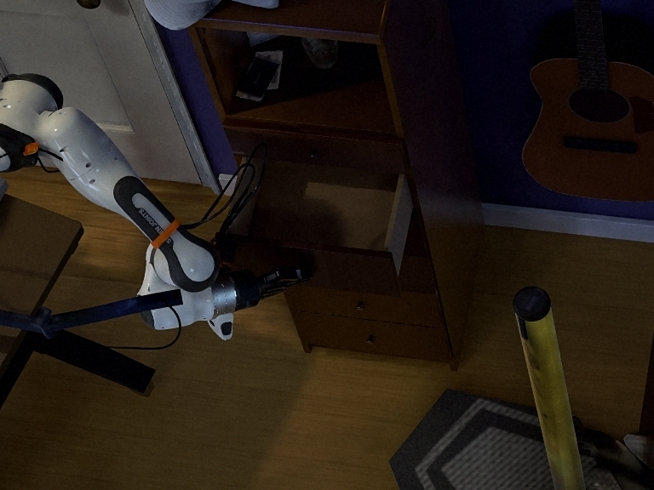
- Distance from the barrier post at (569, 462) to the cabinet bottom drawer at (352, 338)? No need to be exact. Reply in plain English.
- Approximately 0.6 m.
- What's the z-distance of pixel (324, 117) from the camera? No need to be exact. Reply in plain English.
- I'd say 4.3 m.
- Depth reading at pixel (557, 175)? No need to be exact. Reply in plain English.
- The depth is 4.8 m.
